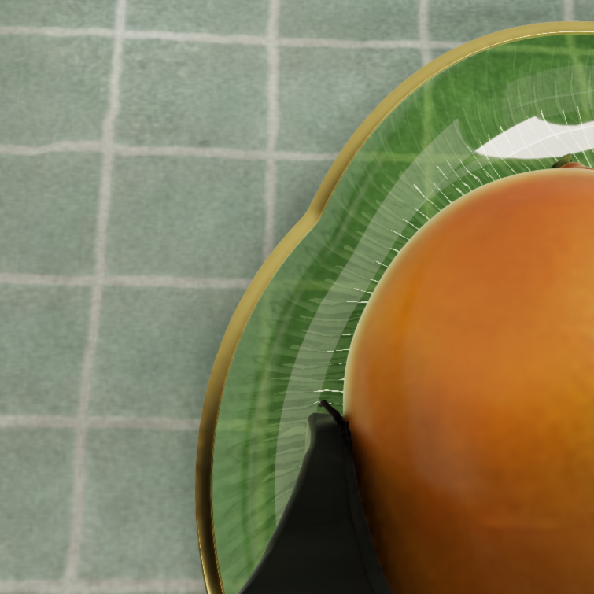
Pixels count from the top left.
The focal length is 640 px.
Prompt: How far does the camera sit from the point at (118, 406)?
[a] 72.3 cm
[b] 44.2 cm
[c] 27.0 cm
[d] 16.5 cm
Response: [d]

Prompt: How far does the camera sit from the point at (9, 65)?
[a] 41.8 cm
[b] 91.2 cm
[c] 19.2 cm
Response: [c]

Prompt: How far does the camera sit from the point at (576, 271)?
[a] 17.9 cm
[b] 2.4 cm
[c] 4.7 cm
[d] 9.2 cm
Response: [d]

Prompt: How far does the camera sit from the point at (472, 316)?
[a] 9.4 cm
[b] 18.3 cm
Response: [a]

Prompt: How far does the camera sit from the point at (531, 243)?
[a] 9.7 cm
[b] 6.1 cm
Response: [a]

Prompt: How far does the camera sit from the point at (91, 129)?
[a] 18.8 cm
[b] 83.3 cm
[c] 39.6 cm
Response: [a]

